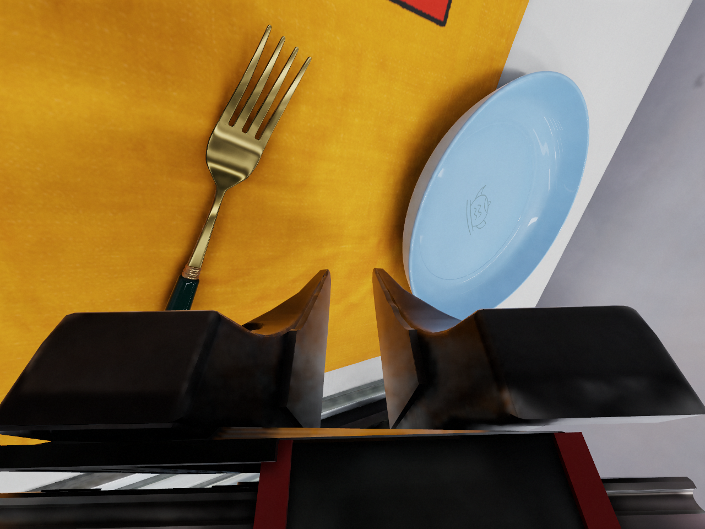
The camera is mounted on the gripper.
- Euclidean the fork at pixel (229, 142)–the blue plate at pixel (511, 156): 0.220 m
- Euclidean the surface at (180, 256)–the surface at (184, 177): 0.042 m
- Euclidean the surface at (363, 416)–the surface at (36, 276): 0.281 m
